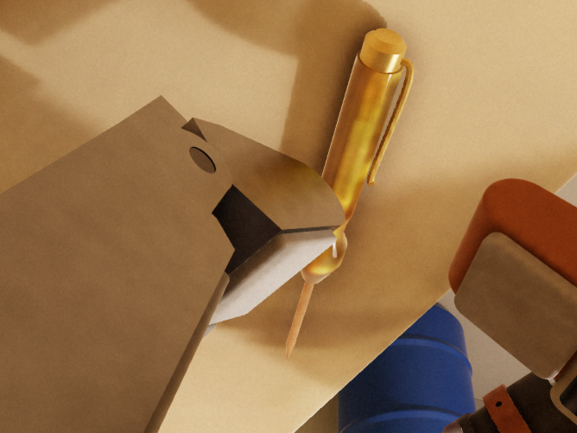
**Question:** When you look at this photo, can you tell me which of the two, the spot at pixel (245, 251) or the spot at pixel (3, 54), is positioned farther away from the camera that took it?
**Answer:** the spot at pixel (3, 54)

**Question:** does the small yellow screwdriver located at (377, 67) sit further than 9 centimetres away from the lens
(Y/N)
**Answer:** Y

**Question:** Can you tell how far the spot at pixel (21, 66) is from the camera? I need it in centimetres.
**Answer:** around 15.8 centimetres

**Question:** Calculate the distance from the spot at pixel (264, 19) to the spot at pixel (275, 360). I need it in centimetres.
**Answer:** around 13.1 centimetres

**Question:** What's the straight distance from the small yellow screwdriver located at (377, 67) over to the spot at pixel (257, 397)? I need it in centimetres.
**Answer:** around 15.5 centimetres

**Question:** Please report the distance between the lens and the spot at pixel (257, 397). I need it in centimetres.
**Answer:** around 25.5 centimetres

**Question:** depth of the spot at pixel (264, 19)
I need it in centimetres.
**Answer:** around 14.5 centimetres

**Question:** If you measured from the camera, would the spot at pixel (275, 360) or the spot at pixel (387, 261) be closer?
**Answer:** the spot at pixel (387, 261)

